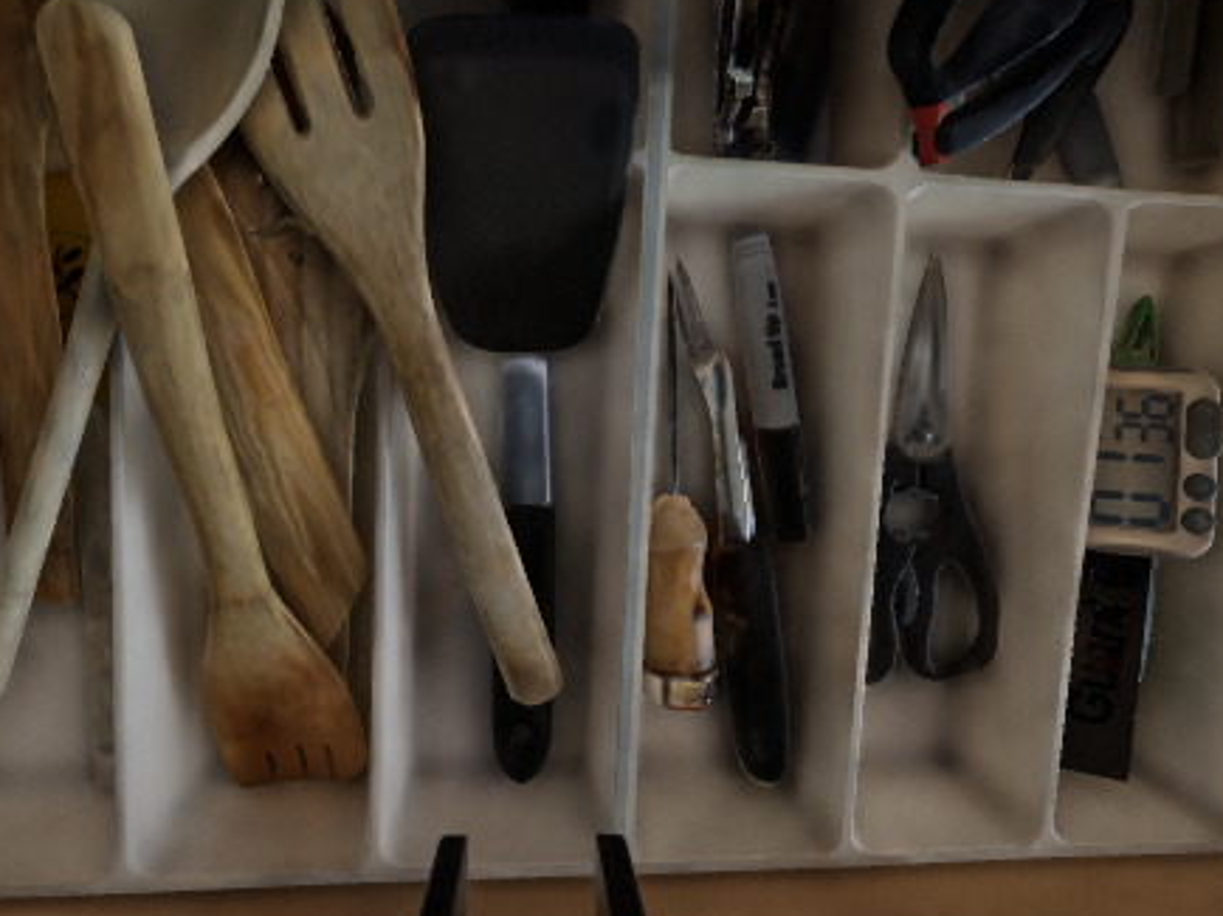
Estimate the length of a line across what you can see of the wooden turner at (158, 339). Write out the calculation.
Physical size ≈ 28.8 cm
Endpoints: (46, 2), (304, 776)
Size in pixels = √((304 - 46)² + (776 - 2)²) = 816 px
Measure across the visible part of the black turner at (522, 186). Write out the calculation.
Physical size ≈ 11.7 cm
Endpoints: (522, 14), (522, 352)
Size in pixels = 352 - 14 = 338 px
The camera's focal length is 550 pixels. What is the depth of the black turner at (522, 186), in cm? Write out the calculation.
Depth = focal length × physical size / size in pixels = 550 × 11.7 / 338 = 19.0 cm
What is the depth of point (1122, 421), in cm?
24.9
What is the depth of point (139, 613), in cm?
20.4
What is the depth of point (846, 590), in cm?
22.8
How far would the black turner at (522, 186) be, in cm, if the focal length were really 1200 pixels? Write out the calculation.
Depth = focal length × physical size / size in pixels = 1200 × 11.7 / 338 = 41.5 cm
